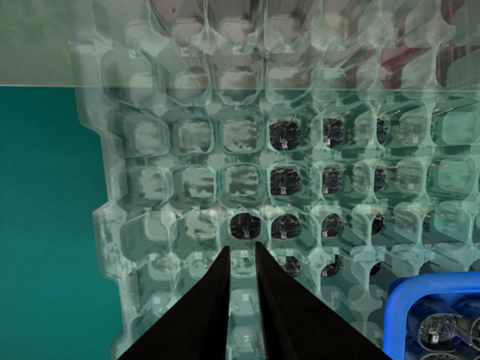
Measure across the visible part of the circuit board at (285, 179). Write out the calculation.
Actual size ~ 2.0 cm
Edges: (285, 168), (285, 195)
Apparent size = 195 - 168 = 27 px
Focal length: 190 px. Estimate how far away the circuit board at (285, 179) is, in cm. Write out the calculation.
Depth = focal length * actual size / apparent size = 190 * 2.0 / 27 = 14.1 cm
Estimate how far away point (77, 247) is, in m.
0.145
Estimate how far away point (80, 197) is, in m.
0.140
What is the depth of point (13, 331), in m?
0.154
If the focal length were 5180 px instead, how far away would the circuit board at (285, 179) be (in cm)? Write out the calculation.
Depth = focal length * actual size / apparent size = 5180 * 2.0 / 27 = 383.7 cm
